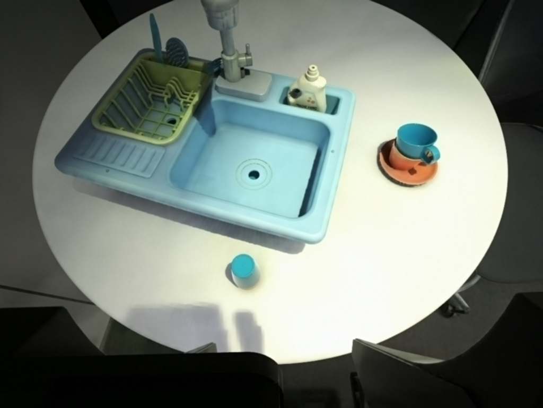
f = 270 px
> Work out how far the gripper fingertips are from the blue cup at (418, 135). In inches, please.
The blue cup at (418, 135) is 17.2 inches away.
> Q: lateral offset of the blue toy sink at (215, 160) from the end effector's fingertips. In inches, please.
Approximately 4.0 inches to the left.
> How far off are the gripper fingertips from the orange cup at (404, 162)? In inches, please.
roughly 15.6 inches
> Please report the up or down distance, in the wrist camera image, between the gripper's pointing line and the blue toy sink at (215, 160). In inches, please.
The blue toy sink at (215, 160) is 1.0 inches up.
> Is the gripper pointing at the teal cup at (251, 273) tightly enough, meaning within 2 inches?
No.
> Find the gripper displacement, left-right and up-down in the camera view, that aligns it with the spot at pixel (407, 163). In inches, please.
Move 8.5 inches to the right and 0.7 inches up to align with the spot at pixel (407, 163).
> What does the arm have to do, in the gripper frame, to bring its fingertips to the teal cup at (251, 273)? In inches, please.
The TCP reaches the teal cup at (251, 273) after a tool-frame translation of 1.3 inches to the left, 3.2 inches down and 6.9 inches forward.
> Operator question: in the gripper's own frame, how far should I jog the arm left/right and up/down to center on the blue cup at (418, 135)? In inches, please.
The alignment correction needed for the blue cup at (418, 135) in the end effector's frame is 9.4 inches to the right and 2.4 inches up.
